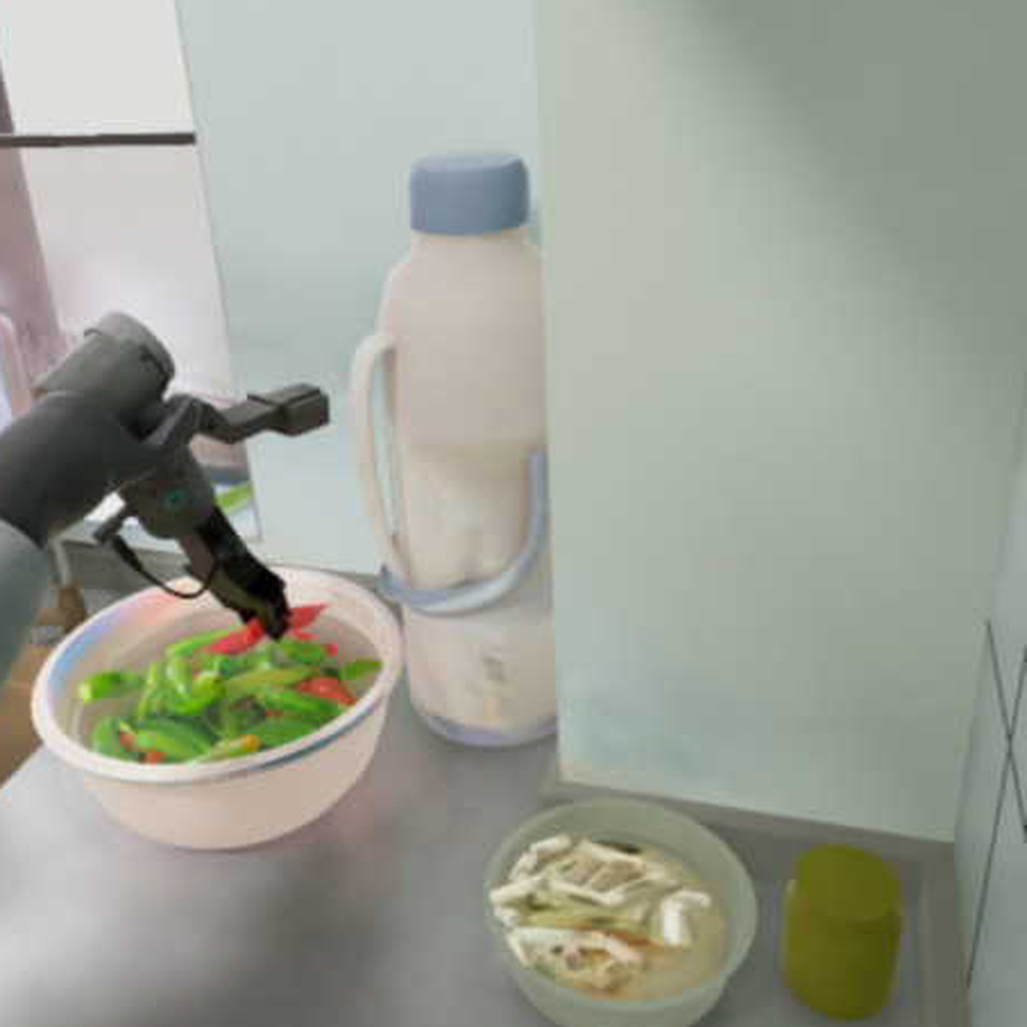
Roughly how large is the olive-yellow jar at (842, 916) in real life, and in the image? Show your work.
True span ≈ 9.9 cm
Opposite edges: (835, 1019), (848, 846)
Span in pixels = √((848 − 835)² + (1019 − 846)²) = 173 px
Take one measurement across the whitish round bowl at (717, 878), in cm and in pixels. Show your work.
True span ≈ 16.9 cm
Opposite edges: (503, 842), (724, 986)
Span in pixels = √((724 − 503)² + (986 − 842)²) = 264 px
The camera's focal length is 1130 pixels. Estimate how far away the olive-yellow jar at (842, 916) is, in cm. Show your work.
Distance from the camera = focal length × true span ÷ span in pixels = 1130 × 9.9 ÷ 173 = 64.7 cm
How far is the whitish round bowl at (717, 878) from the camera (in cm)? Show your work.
Distance from the camera = focal length × true span ÷ span in pixels = 1130 × 16.9 ÷ 264 = 72.3 cm
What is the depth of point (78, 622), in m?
1.107
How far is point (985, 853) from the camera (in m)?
0.607
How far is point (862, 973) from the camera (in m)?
0.648
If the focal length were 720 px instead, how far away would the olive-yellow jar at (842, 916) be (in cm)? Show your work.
Distance from the camera = focal length × true span ÷ span in pixels = 720 × 9.9 ÷ 173 = 41.2 cm
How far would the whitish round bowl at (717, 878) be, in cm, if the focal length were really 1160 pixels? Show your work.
Distance from the camera = focal length × true span ÷ span in pixels = 1160 × 16.9 ÷ 264 = 74.3 cm
